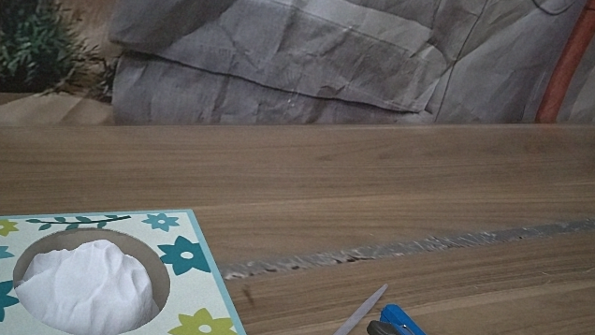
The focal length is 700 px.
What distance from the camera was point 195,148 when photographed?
28.61 inches

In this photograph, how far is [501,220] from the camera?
714mm

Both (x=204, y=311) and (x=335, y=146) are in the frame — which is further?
(x=335, y=146)

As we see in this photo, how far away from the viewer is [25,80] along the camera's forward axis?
2.212 ft

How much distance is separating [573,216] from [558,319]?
0.212 m

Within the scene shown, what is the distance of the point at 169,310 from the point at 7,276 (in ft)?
0.227

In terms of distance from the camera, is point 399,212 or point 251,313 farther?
point 399,212

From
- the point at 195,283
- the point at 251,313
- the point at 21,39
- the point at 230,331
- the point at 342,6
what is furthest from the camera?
the point at 342,6

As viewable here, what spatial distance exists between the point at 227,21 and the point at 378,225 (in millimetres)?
279

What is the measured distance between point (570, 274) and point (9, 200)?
0.497 meters

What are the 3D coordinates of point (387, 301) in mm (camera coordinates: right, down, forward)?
(71, 106, 551)

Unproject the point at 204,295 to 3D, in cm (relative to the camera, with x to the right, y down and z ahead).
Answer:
(-4.1, 5.6, 30.5)

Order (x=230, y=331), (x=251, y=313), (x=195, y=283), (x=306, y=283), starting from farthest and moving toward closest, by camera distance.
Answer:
(x=306, y=283) > (x=251, y=313) > (x=195, y=283) > (x=230, y=331)

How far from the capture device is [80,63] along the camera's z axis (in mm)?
678

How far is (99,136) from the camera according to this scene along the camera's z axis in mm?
709

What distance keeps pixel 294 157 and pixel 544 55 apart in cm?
43.6

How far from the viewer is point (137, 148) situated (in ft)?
2.303

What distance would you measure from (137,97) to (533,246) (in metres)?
0.429

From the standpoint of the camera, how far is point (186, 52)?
749mm

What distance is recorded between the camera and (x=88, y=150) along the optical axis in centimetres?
67.9

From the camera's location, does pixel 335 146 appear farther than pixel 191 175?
Yes

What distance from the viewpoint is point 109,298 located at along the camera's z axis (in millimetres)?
285

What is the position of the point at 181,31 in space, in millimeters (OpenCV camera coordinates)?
(-121, -141, 732)
